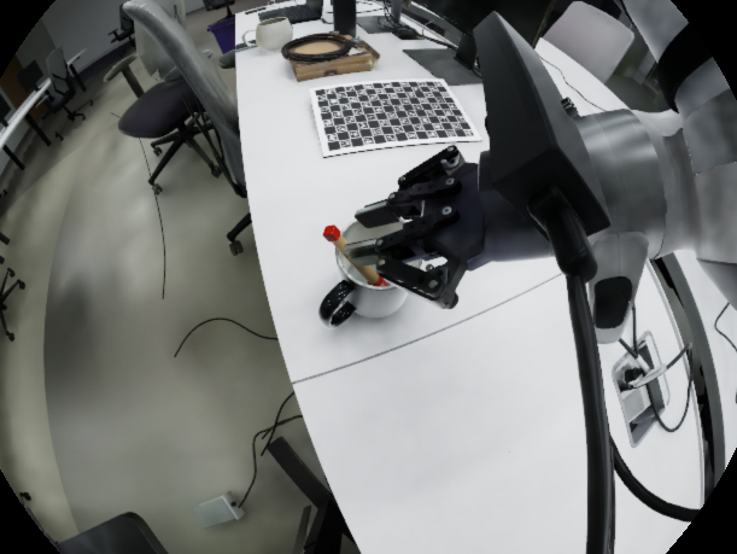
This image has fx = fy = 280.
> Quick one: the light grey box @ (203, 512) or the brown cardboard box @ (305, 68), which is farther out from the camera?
light grey box
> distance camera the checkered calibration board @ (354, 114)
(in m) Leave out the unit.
0.464
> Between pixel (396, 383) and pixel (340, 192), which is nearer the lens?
pixel (396, 383)
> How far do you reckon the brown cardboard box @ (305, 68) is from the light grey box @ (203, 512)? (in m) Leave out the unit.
1.453
